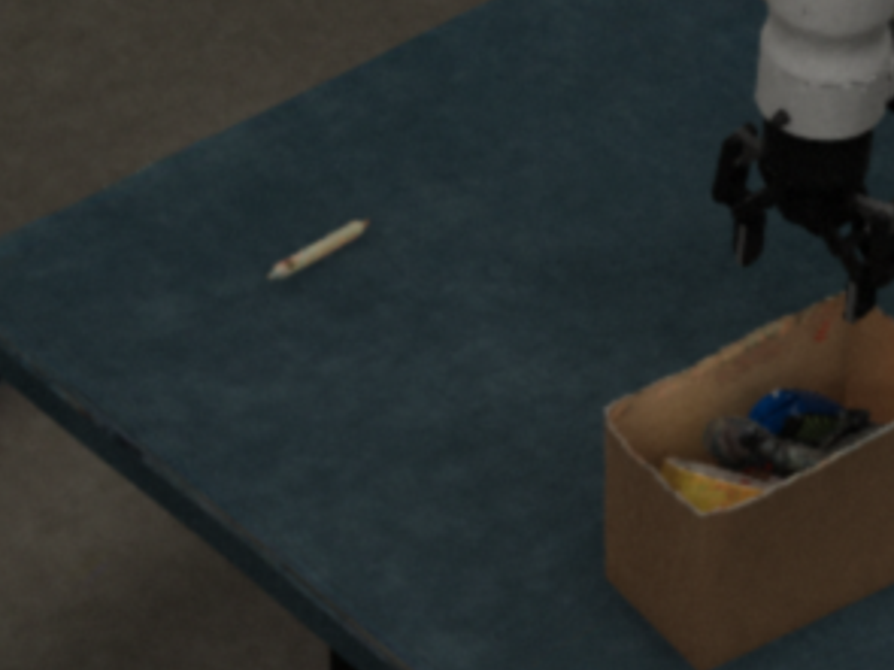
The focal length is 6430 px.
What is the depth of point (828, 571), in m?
4.509
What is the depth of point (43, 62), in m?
6.217
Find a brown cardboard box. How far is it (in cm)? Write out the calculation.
Pixel: (774, 544)
Endpoints: (721, 348), (848, 602)
Size in pixels = sqrt((848 - 721)^2 + (602 - 348)^2) = 284 px
Physical size ≈ 20.1 cm
Distance = focal length * physical size / size in pixels = 6430 * 20.1 / 284 = 455.1 cm
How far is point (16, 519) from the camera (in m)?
5.705
